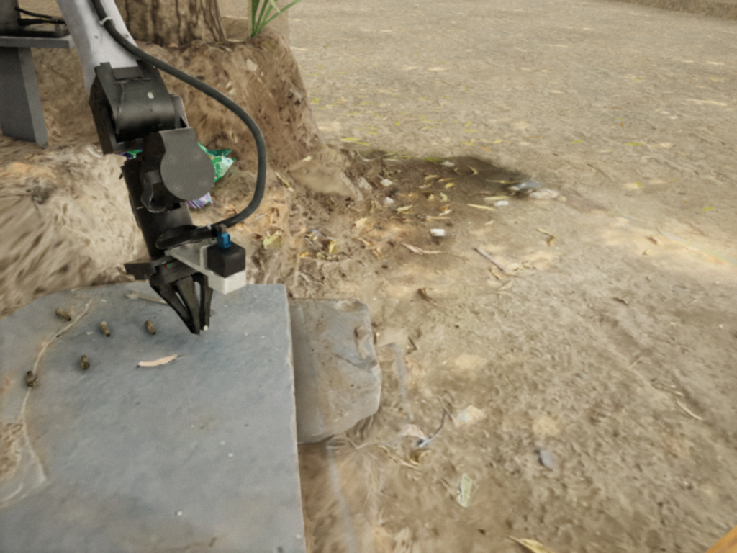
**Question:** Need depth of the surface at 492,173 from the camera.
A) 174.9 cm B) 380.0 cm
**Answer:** A

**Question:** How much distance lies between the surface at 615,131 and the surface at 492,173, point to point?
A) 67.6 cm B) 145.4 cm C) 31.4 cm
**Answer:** A

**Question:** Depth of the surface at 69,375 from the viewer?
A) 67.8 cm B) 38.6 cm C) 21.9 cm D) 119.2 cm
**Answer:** A

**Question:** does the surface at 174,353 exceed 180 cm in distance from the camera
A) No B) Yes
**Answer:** A

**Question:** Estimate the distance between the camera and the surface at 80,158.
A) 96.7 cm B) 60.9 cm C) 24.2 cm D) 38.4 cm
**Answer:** A

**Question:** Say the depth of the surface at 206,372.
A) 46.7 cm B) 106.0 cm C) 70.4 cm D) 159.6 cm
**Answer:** C

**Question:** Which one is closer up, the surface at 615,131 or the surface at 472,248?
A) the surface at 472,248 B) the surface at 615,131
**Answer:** A

